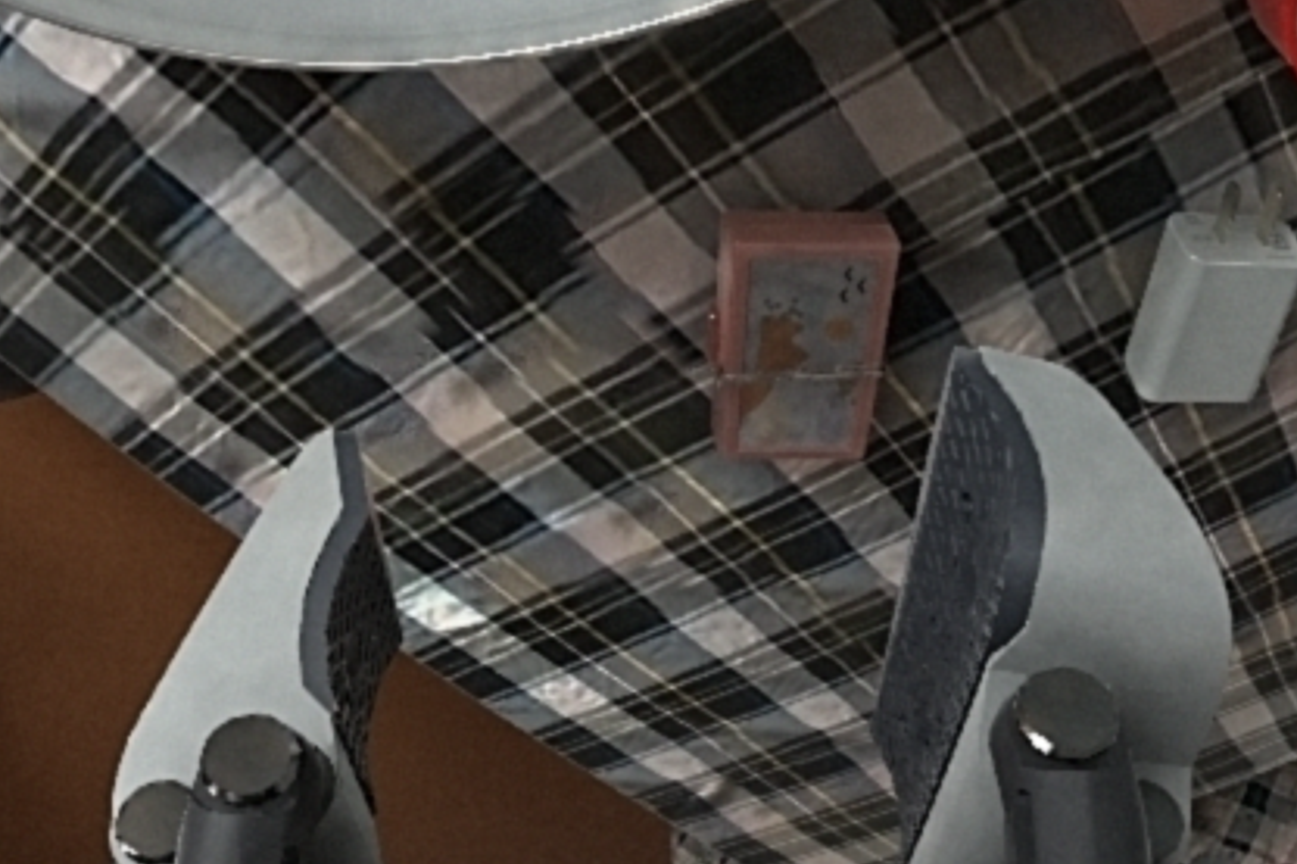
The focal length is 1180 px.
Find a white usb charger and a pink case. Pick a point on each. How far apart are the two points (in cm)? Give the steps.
White usb charger: pixel (1226, 297), depth: about 26.5 cm
Pink case: pixel (777, 266), depth: about 27.5 cm
Offset across the image: about 11.4 cm
Depth offset = 27.5 - 26.5 = 1.0 cm
Total distance = sqrt(offset across the image^2 + depth offset^2) = sqrt(11.4^2 + 1.0^2) = 11.4 cm
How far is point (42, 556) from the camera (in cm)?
165.4
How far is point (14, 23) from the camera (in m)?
0.247
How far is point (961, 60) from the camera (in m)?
0.249
